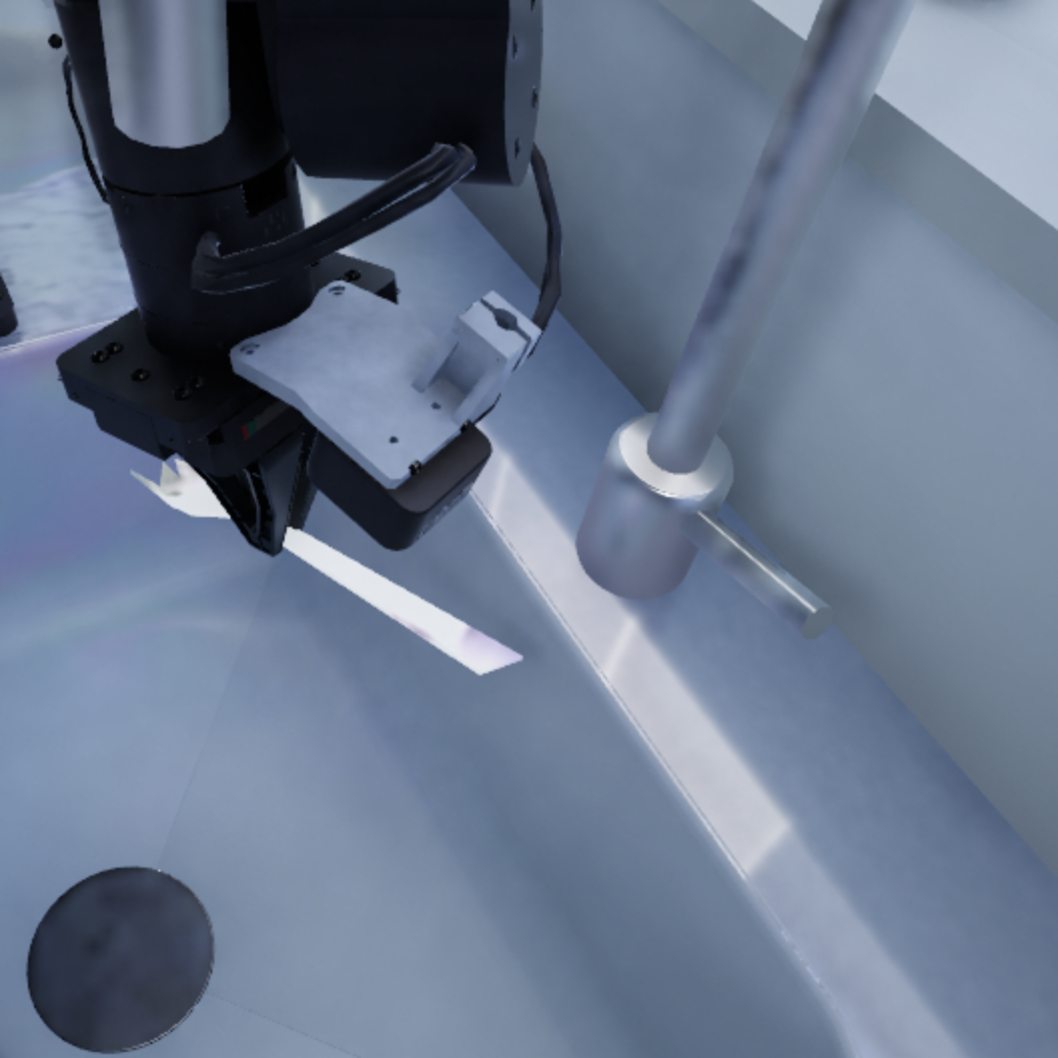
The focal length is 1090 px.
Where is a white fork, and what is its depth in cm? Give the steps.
Pixel: (389, 600)
Opposite edges: (284, 543), (504, 667)
Size in the image = √((504 − 284)² + (667 − 543)²) = 253 px
Physical size ≈ 9.8 cm
Distance = focal length × physical size ÷ size in the image = 1090 × 9.8 ÷ 253 = 42.2 cm
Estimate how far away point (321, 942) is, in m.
0.49
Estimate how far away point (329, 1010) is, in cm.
47.3
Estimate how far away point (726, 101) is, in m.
0.38
